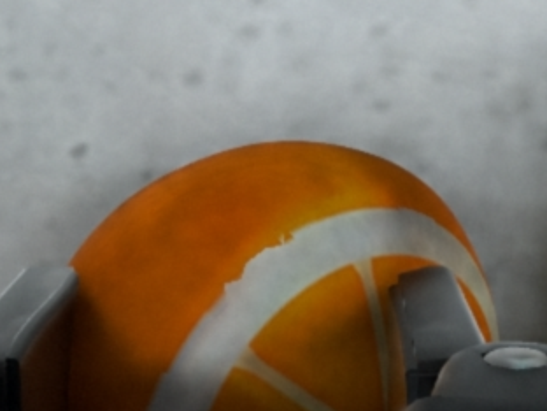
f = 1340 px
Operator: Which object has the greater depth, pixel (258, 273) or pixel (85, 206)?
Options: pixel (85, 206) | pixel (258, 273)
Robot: pixel (85, 206)
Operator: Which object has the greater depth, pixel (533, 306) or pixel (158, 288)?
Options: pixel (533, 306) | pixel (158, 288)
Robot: pixel (533, 306)
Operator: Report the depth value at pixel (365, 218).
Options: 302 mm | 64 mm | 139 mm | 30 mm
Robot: 139 mm
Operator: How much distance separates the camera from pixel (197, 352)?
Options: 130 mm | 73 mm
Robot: 130 mm
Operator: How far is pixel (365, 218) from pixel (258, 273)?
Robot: 14 mm
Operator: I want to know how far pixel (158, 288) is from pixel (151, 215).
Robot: 10 mm
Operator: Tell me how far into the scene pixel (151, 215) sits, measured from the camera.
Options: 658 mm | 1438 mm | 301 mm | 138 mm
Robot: 138 mm
